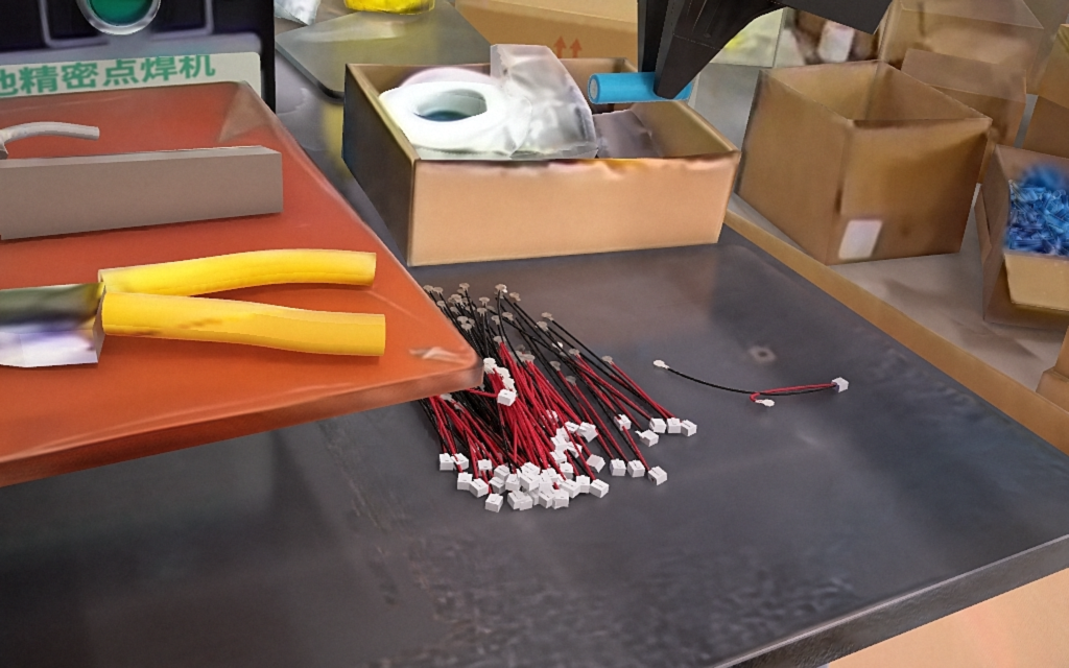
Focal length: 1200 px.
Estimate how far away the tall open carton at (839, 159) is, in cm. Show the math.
Real size ~ 44.7 cm
Opposite edges: (744, 135), (973, 193)
Size in pixels = sqrt((973 - 744)**2 + (193 - 135)**2) = 236 px
Depth = focal length * real size / size in pixels = 1200 * 44.7 / 236 = 227.3 cm
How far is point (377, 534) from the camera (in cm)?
39.4
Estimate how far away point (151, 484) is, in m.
0.41
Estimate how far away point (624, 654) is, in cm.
35.8
